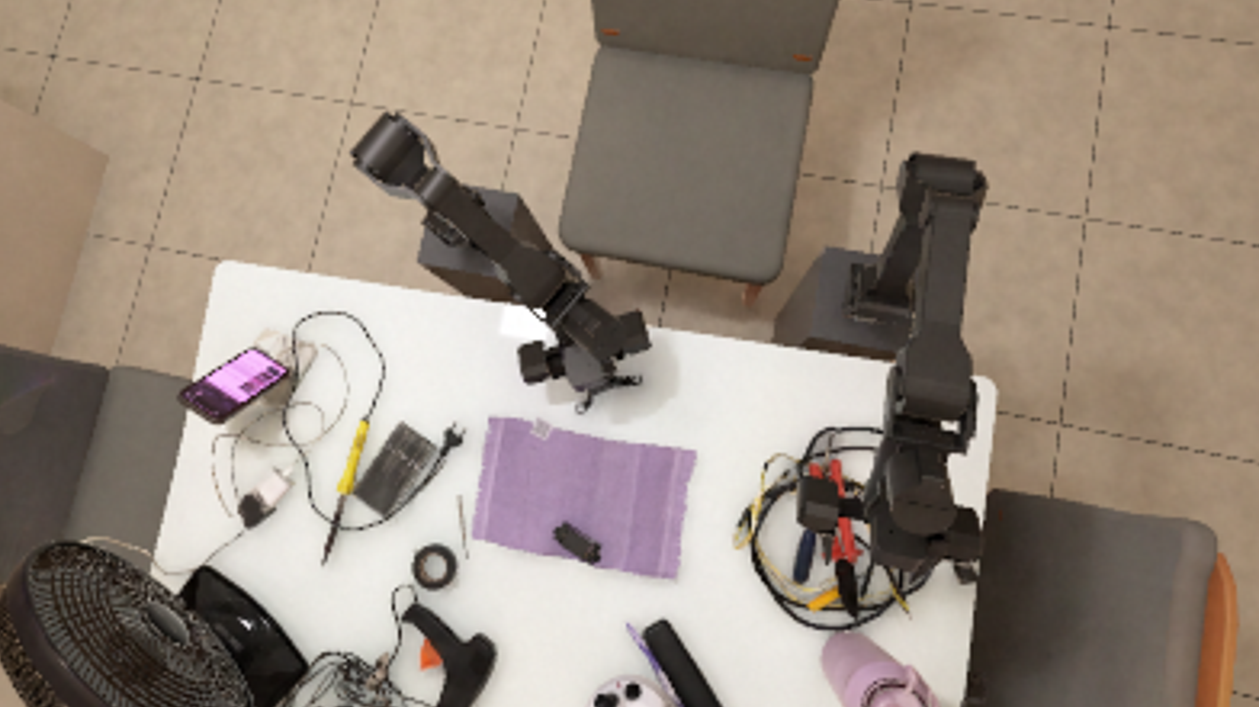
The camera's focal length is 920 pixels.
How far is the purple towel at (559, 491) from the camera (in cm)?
136.7
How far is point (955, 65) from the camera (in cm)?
218.2
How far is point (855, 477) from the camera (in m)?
1.319
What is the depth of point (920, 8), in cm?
222.1
